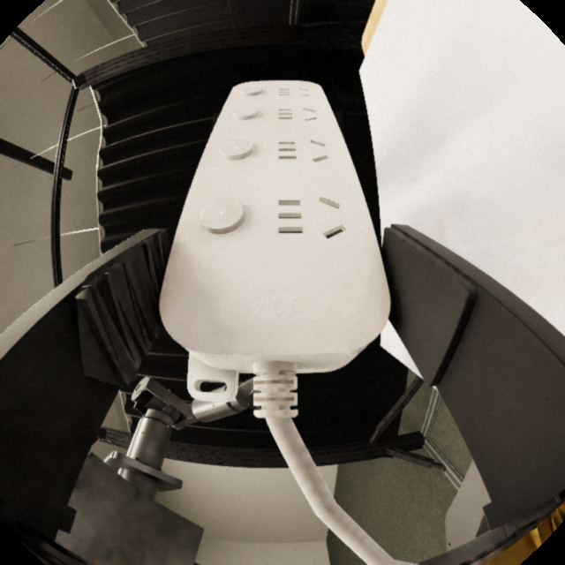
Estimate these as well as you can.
Input: More than 20 inches between the camera and the surface at 278,26? (Y/N)
Output: Y
Input: depth of the white power cord at 350,529
(Unit: inches)
Output: It's 1.8 inches away.
Input: Let me know the depth of the surface at 312,237. (Unit: inches)
Output: Depth: 3.1 inches.
